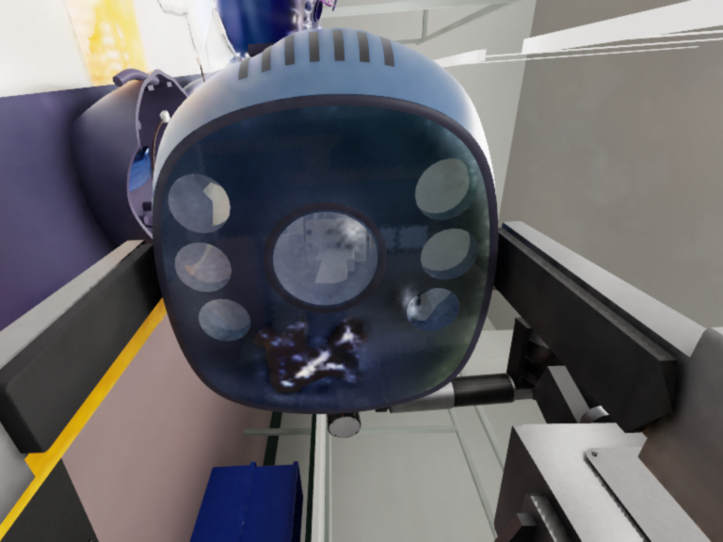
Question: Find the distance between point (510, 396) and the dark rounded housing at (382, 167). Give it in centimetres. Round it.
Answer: 74 centimetres

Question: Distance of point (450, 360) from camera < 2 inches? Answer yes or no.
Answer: No

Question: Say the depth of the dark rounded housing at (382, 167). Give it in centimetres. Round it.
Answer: 6 centimetres

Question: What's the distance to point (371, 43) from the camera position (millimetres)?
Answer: 71 millimetres

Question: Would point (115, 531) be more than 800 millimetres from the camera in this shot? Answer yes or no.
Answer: Yes

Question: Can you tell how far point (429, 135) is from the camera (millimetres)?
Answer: 62 millimetres

